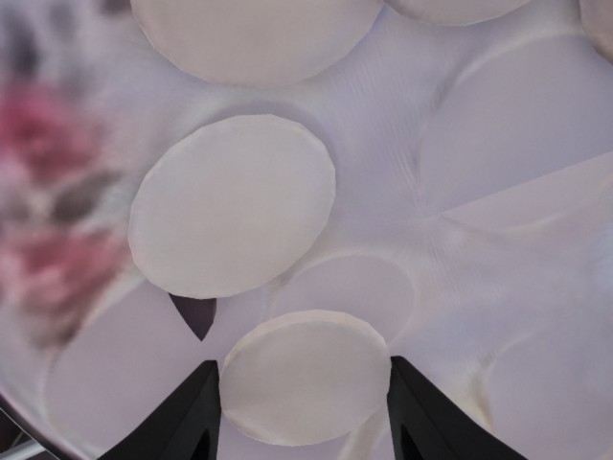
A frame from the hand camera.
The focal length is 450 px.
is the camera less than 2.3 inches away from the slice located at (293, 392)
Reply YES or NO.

NO.

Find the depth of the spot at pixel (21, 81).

3.1 inches.

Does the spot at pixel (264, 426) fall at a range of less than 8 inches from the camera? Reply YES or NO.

YES.

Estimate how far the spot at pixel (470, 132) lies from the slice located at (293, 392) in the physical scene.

3.0 inches.

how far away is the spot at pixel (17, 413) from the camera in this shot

4.4 inches.

